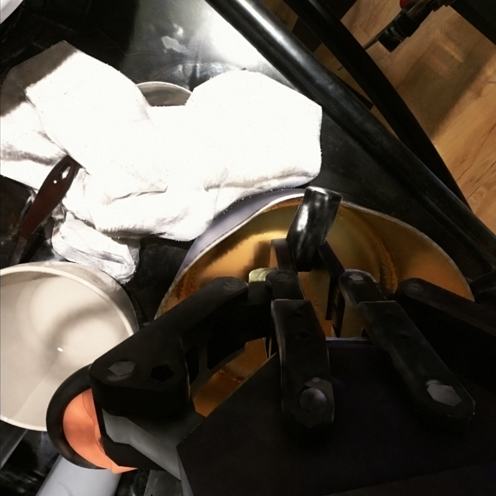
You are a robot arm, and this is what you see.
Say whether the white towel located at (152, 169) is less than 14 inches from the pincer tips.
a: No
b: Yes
b
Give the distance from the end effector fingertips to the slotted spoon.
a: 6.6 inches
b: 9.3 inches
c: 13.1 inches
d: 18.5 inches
b
